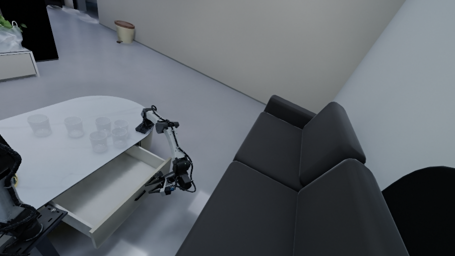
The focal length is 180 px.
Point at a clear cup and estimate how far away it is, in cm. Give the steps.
Pixel: (95, 136)
Opposite edges: (97, 130), (97, 152)
Apparent size = 152 - 130 = 22 px
Real size ~ 11.8 cm
Distance = focal length * real size / apparent size = 180 * 11.8 / 22 = 96.5 cm
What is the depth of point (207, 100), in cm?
269.9
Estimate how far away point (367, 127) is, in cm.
156.0
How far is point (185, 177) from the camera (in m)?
0.970
